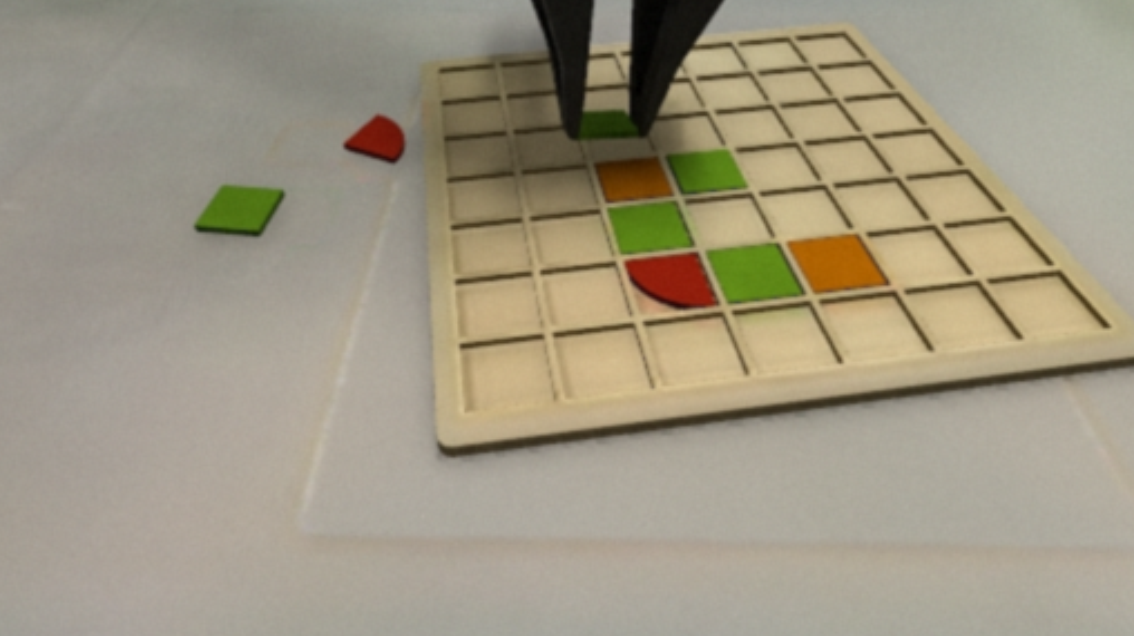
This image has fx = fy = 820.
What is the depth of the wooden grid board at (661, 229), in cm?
30.9
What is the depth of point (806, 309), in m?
0.271
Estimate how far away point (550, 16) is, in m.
0.266
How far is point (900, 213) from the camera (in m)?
0.307
